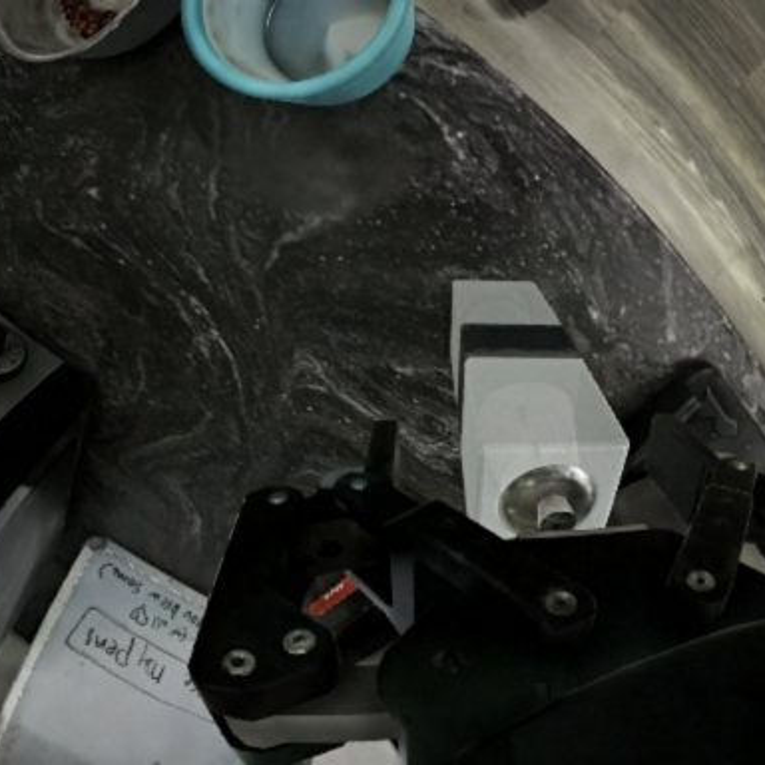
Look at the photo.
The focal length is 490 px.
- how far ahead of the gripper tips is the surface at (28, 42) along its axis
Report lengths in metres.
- Approx. 0.049 metres
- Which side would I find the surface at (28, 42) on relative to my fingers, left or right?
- Left
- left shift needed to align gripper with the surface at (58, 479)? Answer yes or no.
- Yes
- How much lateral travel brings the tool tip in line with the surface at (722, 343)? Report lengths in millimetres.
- Right by 163 millimetres
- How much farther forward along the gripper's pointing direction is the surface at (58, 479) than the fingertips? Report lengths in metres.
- Approx. 0.089 metres
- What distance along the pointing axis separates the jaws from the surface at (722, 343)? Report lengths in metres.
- Approx. 0.122 metres
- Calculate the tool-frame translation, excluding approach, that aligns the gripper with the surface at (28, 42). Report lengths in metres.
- Left by 0.240 metres; up by 0.187 metres
